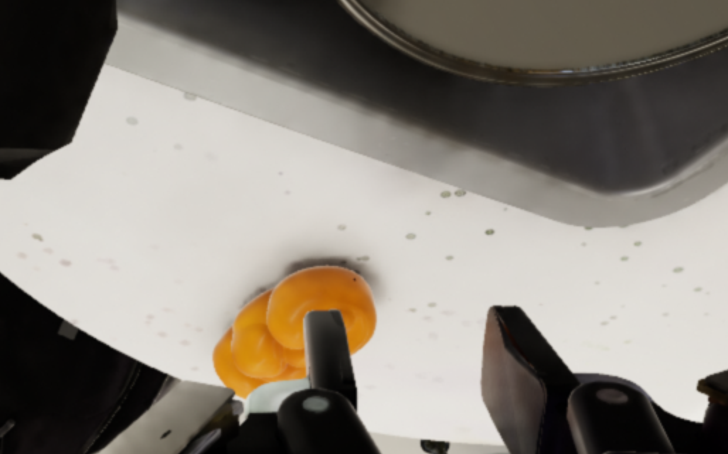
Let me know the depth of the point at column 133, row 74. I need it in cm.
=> About 18.6 centimetres from the camera.
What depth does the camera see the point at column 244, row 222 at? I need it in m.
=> The camera is 0.233 metres from the point at column 244, row 222.
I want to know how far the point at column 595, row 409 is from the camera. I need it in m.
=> About 0.124 metres.
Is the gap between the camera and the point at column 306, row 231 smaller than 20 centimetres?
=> no
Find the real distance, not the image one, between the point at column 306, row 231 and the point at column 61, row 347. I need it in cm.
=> They're about 75.8 centimetres apart.
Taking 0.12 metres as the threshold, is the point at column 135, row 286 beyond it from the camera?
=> yes
